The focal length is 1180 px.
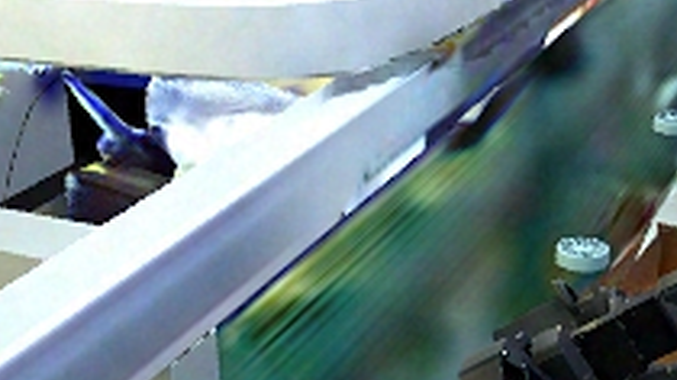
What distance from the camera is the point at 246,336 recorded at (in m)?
1.42

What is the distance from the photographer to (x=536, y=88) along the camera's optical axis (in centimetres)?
232.0

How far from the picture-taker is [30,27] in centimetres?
69.4

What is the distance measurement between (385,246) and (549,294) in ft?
0.82

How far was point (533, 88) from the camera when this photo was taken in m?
2.32

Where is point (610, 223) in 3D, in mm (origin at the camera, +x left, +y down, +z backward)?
(-376, 49, -1718)

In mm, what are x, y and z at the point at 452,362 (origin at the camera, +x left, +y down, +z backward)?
(-128, 196, -1361)

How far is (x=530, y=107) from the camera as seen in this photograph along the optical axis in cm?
221.2

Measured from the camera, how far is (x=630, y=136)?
6.734 feet

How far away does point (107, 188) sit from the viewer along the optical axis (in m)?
1.58

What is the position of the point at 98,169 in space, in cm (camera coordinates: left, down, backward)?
(33.9, -3.1, -164.9)

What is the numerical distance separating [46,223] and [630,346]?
41.3 centimetres

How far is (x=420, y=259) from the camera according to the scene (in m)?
1.62

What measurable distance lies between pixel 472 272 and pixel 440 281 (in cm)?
5.1

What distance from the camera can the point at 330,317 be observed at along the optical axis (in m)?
1.47
